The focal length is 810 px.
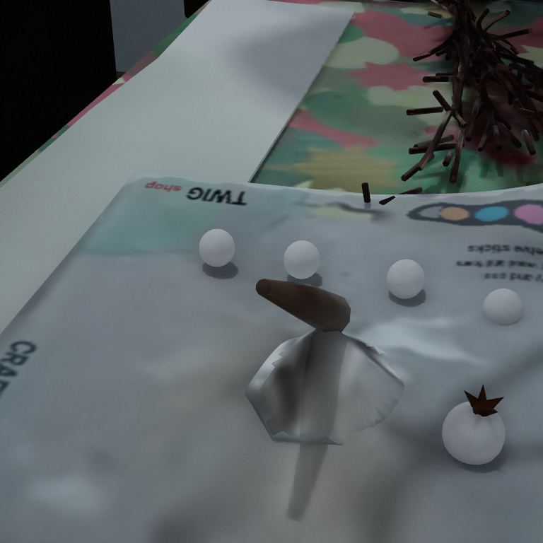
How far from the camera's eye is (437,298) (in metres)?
0.211

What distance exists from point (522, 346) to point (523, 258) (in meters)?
0.035

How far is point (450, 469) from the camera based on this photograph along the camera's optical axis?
161 mm

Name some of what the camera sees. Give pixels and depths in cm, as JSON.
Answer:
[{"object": "brown twigs", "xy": [516, 94], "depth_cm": 31.1}, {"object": "white ball", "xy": [485, 433], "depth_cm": 15.8}, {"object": "stick", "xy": [320, 317], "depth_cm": 16.5}, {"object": "foam ball", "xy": [401, 278], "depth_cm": 20.7}]

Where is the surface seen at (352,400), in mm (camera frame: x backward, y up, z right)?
(-171, -27, 17)

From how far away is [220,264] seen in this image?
0.720 feet

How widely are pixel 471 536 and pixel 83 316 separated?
0.107 metres

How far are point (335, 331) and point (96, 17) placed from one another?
58.4 centimetres

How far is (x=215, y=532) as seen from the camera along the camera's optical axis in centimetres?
15.1

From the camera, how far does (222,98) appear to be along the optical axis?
330mm

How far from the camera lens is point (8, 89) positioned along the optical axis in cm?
65.1

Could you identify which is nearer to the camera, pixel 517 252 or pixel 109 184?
pixel 517 252

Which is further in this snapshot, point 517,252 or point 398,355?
point 517,252

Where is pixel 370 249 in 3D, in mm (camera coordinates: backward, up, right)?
(-231, 6, 28)

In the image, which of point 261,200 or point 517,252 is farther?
point 261,200

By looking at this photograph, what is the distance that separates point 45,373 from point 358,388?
0.071 metres

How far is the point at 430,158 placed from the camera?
0.897 feet

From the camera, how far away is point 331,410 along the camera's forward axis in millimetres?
171
